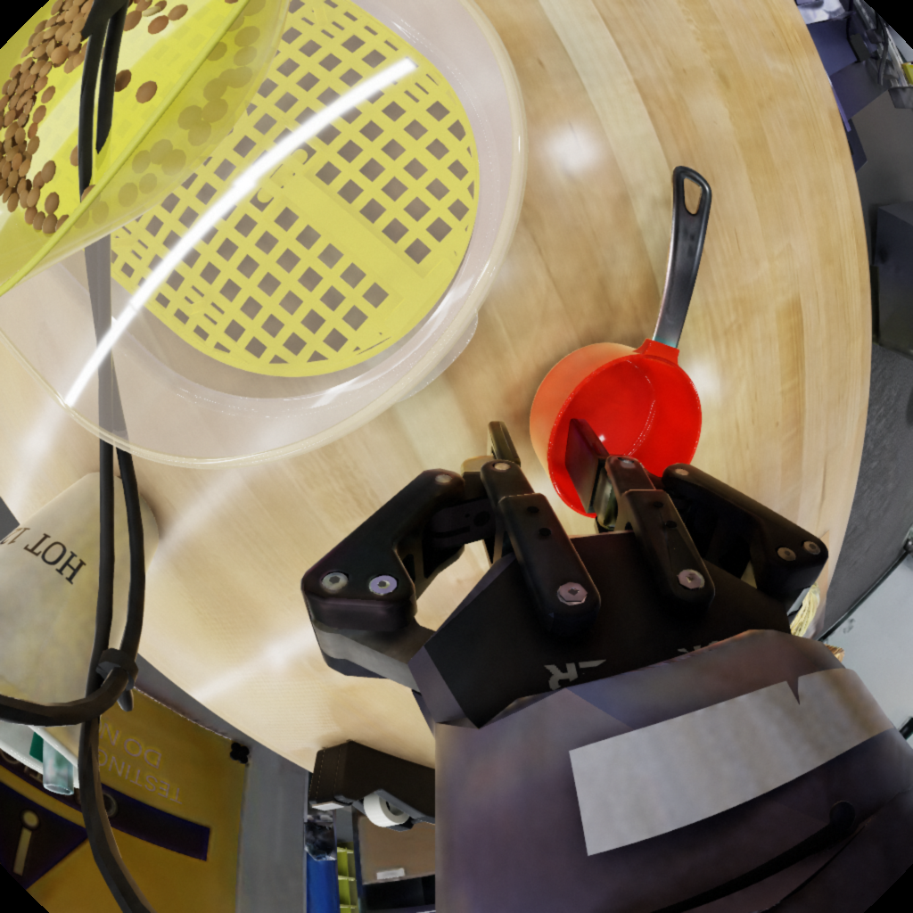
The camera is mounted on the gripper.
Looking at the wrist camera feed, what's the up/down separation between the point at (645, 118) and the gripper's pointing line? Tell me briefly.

Approximately 146 millimeters up.

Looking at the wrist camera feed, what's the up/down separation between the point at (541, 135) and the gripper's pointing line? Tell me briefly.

Approximately 127 millimeters up.

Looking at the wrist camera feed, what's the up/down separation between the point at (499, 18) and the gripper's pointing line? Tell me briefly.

Approximately 183 millimeters up.

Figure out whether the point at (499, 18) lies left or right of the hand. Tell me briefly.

The point at (499, 18)? left.

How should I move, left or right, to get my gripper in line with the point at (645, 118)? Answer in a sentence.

I'm going with right.

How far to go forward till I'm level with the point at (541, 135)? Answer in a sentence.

That'd be 19 millimeters.

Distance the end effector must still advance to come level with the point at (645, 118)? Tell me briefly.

26 millimeters ahead.

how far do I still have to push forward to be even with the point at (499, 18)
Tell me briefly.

Roughly 17 millimeters ahead of the tips.

